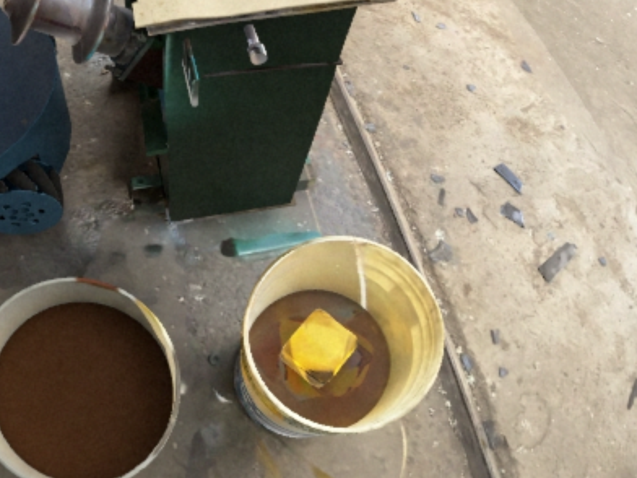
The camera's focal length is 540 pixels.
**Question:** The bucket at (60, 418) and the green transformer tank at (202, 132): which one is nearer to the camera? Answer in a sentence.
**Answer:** The nearer one is the bucket.

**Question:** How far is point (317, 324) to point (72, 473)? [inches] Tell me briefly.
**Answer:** About 18.4 in, straight-line.

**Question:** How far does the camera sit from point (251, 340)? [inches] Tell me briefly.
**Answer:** Approximately 36.9 in.

